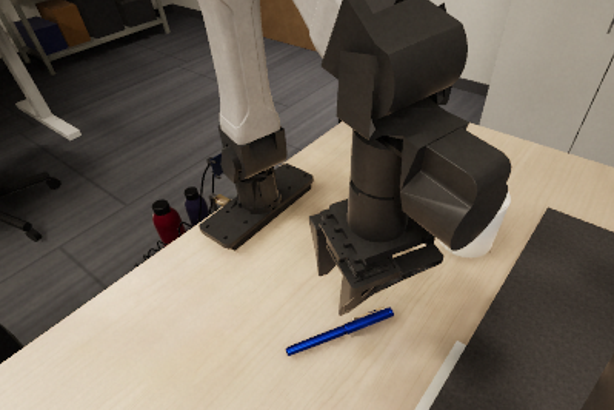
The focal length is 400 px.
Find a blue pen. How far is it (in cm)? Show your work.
Location: (294, 349)
Endpoints: (286, 352), (345, 329)
Size in the image = √((345 - 286)² + (352 - 329)²) = 63 px
True size ≈ 7.5 cm
Distance = focal length × true size / size in the image = 400 × 7.5 / 63 = 47.6 cm
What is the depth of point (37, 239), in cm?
164.5
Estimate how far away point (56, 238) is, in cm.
167.7
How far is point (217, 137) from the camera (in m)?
2.20
